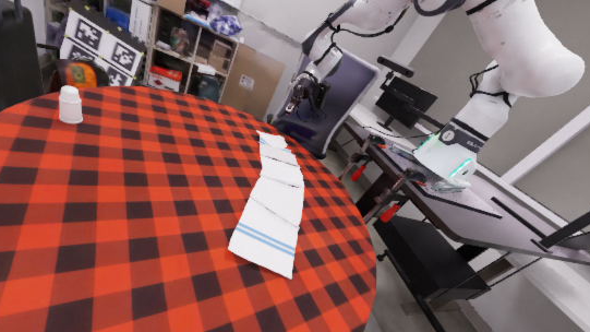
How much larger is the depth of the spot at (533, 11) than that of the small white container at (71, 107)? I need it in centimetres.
17.5 centimetres
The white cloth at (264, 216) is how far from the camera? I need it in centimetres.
50.0 centimetres
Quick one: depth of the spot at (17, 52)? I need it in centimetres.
100.6 centimetres
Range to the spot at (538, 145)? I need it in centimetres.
179.4 centimetres
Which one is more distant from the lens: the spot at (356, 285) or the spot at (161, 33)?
The spot at (161, 33)
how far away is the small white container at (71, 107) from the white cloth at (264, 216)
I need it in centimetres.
47.2 centimetres
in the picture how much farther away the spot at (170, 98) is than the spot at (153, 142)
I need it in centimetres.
21.9 centimetres
